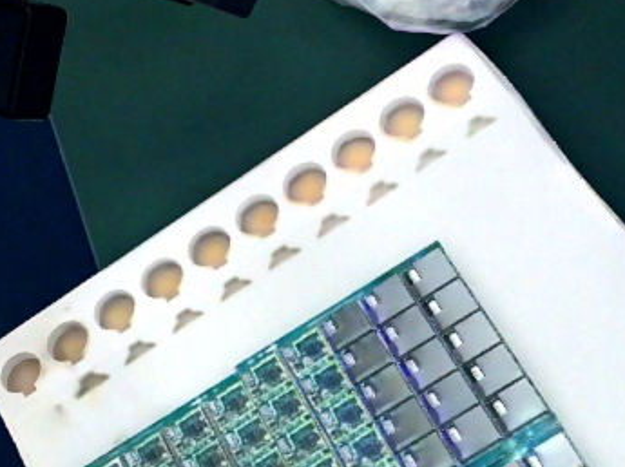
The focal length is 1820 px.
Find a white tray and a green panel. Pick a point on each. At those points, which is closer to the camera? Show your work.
White tray: at (67, 335), depth: about 88.8 cm
Green panel: at (388, 446), depth: about 77.2 cm
Comparison: 77.2 < 88.8
Closer: green panel
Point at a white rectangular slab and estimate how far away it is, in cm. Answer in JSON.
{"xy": [580, 350], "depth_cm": 75.9}
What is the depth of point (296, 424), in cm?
79.6
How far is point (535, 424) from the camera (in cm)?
74.8
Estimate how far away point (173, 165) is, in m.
0.918
